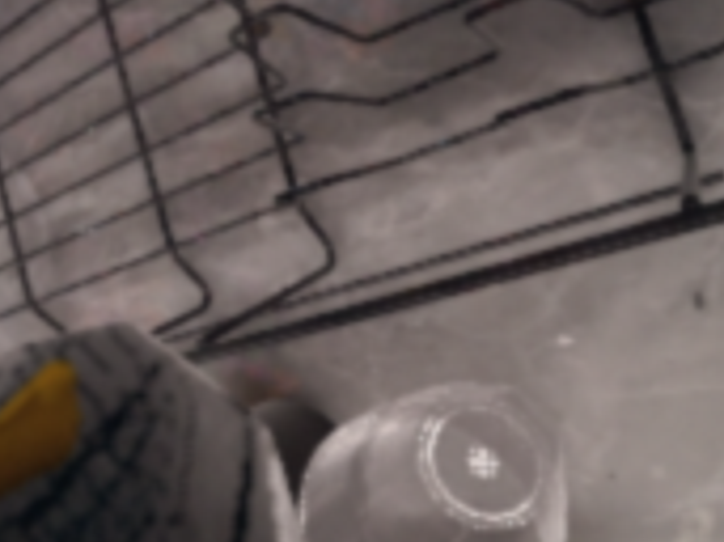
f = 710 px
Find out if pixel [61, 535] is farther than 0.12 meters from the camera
nope
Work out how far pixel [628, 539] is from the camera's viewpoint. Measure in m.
0.295 meters
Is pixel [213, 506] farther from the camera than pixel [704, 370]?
nope
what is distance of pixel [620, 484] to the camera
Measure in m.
0.294 meters
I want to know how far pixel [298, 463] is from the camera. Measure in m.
0.299 meters
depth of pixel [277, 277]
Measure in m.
0.347 meters
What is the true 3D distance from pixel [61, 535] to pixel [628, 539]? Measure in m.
0.271 meters
